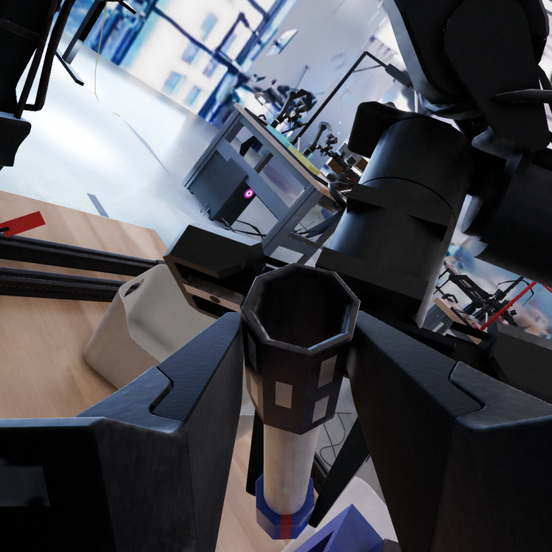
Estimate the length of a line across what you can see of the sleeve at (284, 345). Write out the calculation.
Real size ≈ 2.2 cm
Edges: (242, 336), (347, 360)
Apparent size = √((347 - 242)² + (360 - 336)²) = 108 px
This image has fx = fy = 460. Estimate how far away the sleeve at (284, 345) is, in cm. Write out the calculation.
Distance = focal length · real size / apparent size = 460 · 2.2 / 108 = 9.4 cm
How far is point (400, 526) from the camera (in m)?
0.076
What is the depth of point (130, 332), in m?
0.527
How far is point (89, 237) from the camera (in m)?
0.626
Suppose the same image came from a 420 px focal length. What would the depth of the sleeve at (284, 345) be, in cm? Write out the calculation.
Distance = focal length · real size / apparent size = 420 · 2.2 / 108 = 8.6 cm
